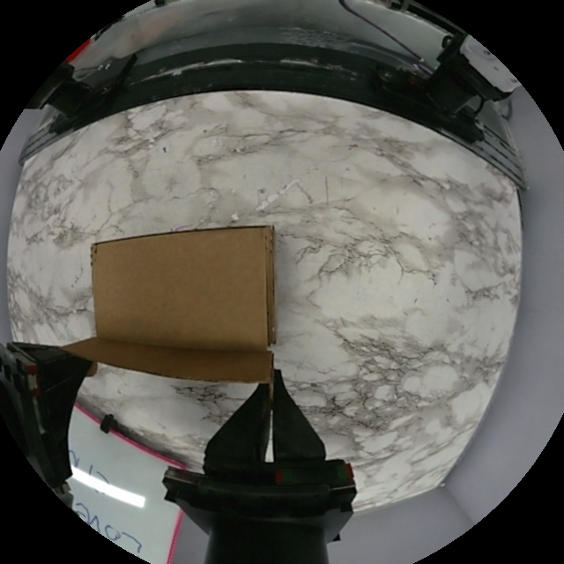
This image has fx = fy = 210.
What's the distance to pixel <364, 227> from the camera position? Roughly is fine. 0.21 metres
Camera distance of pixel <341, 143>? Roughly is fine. 0.20 metres
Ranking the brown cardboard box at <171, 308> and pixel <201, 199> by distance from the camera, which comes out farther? Pixel <201, 199>
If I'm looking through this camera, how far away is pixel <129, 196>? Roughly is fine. 0.20 metres
